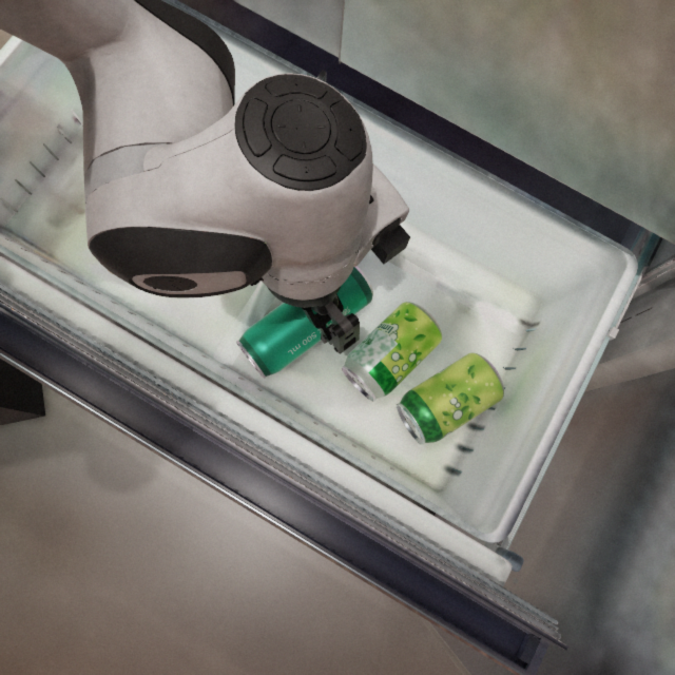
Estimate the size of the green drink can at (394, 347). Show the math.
True span ≈ 12.5 cm
Endpoints: (355, 387), (429, 313)
Span in the image = √((429 − 355)² + (387 − 313)²) = 105 px
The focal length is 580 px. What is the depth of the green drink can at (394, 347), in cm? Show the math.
Distance = focal length × true span / span in the image = 580 × 12.5 / 105 = 69.0 cm
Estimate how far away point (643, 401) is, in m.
0.638
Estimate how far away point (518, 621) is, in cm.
45.4
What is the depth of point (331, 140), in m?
0.306
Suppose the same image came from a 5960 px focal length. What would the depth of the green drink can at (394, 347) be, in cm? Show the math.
Distance = focal length × true span / span in the image = 5960 × 12.5 / 105 = 709.5 cm
